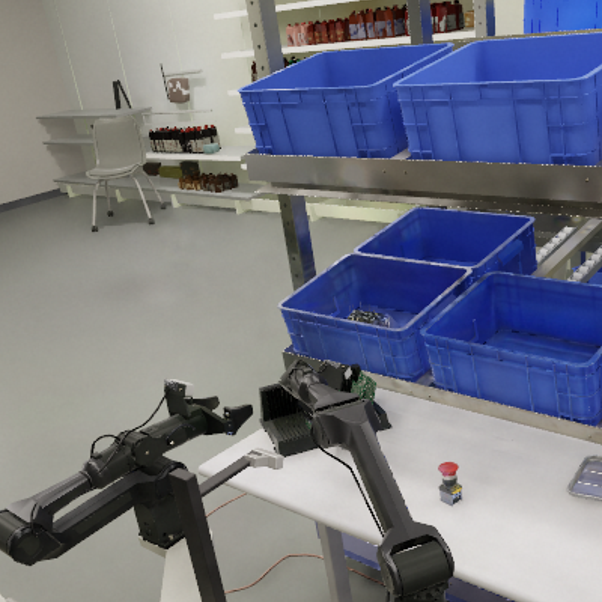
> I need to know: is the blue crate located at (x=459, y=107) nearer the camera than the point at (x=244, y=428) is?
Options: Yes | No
Yes
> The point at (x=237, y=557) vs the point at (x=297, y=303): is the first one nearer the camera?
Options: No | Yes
No
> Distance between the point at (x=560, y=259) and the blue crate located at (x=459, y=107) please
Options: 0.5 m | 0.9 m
0.9 m
